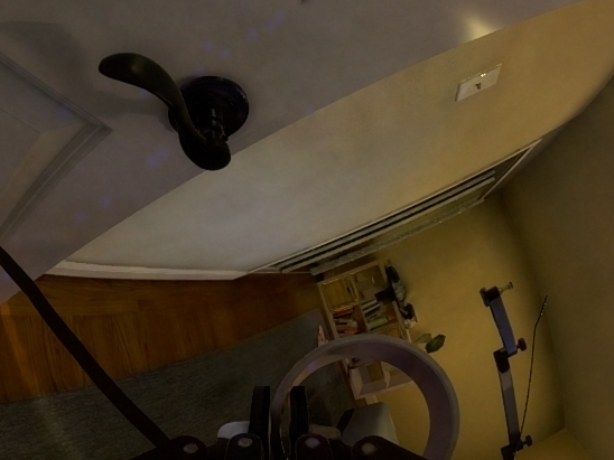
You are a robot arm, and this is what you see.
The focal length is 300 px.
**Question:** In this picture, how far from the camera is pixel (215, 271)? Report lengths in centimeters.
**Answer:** ~147.5 centimeters.

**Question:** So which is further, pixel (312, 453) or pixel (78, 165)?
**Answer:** Pixel (78, 165).

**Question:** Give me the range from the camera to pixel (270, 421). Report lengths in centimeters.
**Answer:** ~10.9 centimeters.

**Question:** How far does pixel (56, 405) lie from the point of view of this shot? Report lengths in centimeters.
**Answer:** ~56.6 centimeters.

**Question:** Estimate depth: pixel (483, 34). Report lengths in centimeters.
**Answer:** ~20.3 centimeters.

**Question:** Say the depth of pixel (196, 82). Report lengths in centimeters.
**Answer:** ~18.1 centimeters.

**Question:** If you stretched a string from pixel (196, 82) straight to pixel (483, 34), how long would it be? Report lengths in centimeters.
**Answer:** ~25.6 centimeters.

